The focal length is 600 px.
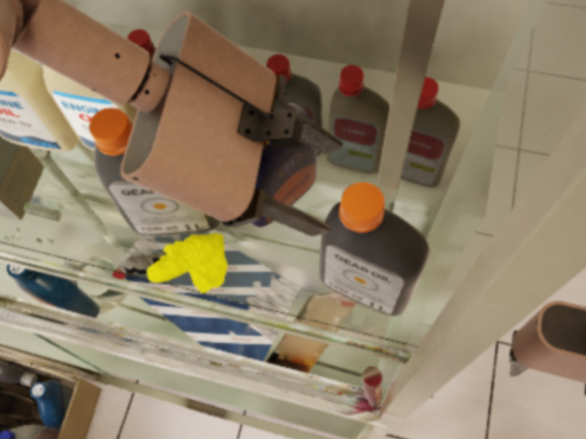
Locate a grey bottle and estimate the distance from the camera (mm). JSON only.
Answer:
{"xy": [349, 269], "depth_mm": 693}

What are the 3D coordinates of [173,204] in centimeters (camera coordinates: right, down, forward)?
(-14.8, -1.9, 74.8)

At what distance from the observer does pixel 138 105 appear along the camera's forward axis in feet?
1.507

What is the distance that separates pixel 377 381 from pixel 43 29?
0.538 m

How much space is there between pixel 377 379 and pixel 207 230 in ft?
0.986

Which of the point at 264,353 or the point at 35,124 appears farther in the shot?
the point at 264,353

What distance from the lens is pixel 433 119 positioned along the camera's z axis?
39.29 inches

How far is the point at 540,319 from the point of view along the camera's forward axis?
610mm

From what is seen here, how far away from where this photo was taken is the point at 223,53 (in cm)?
49.3

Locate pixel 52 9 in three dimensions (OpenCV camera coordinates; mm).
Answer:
(-161, -141, 400)

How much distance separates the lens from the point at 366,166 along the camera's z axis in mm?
1174

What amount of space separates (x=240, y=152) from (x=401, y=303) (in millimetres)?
332

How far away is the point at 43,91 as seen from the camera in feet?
2.603

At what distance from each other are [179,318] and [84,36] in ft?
2.600

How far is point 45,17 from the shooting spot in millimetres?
397

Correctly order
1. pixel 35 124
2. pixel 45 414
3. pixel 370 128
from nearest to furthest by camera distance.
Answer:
1. pixel 35 124
2. pixel 370 128
3. pixel 45 414

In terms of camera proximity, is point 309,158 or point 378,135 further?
point 378,135

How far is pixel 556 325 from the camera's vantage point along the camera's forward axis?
1.991 feet
